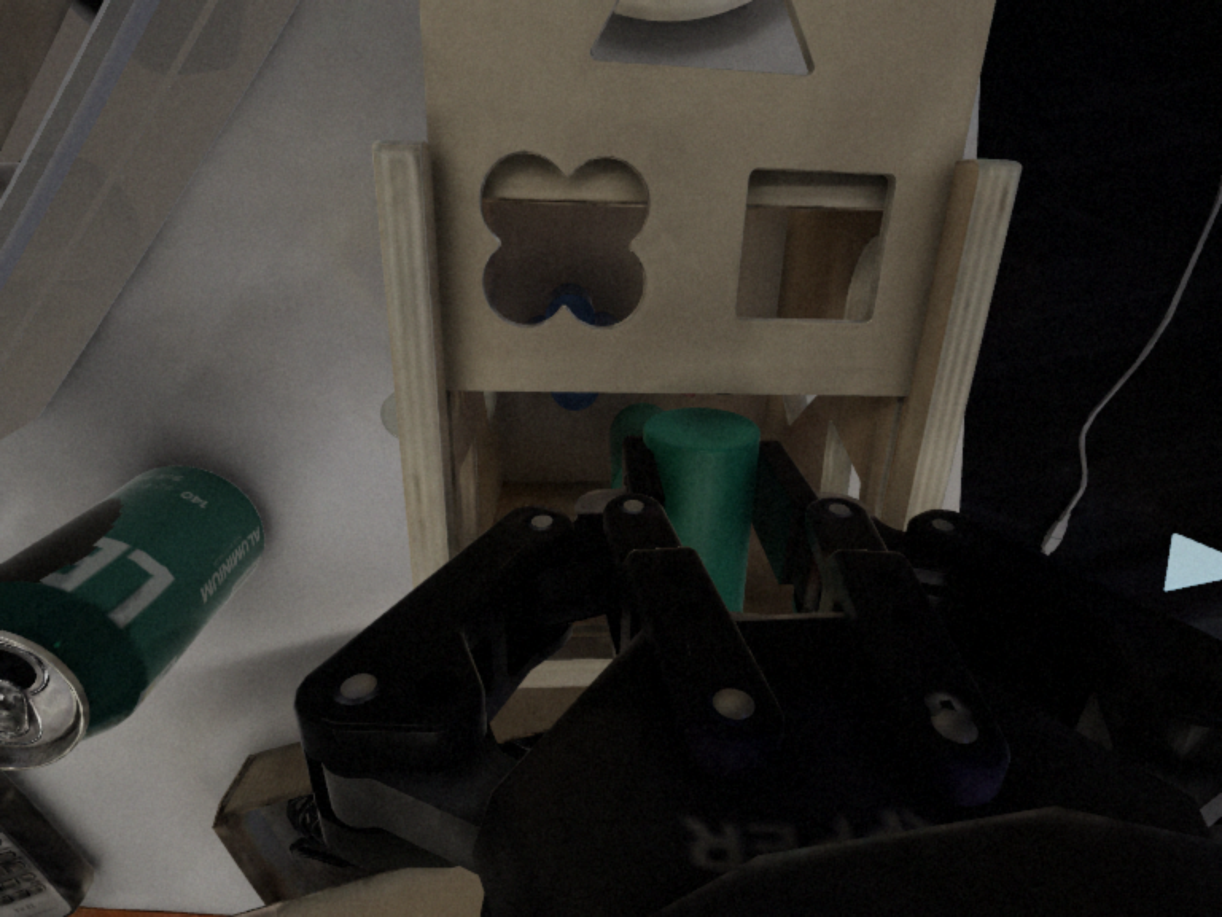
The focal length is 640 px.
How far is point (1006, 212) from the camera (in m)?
0.144
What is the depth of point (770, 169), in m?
0.149
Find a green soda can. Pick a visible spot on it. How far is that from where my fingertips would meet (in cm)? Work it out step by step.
Where the fingertips would meet: at (697, 470), depth ≈ 17.4 cm
Green soda can: at (175, 540), depth ≈ 24.8 cm
Ahead = object depth - fingertip depth = 24.8 - 17.4 = 7.4 cm
Right of the fingertips ≈ -19.1 cm
Down from the fingertips ≈ 2.8 cm
Total distance = √(ahead² + right² + down²) = √(7.4² + (-19.1)² + 2.8²) = 20.7 cm
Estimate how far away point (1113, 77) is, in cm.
94.8
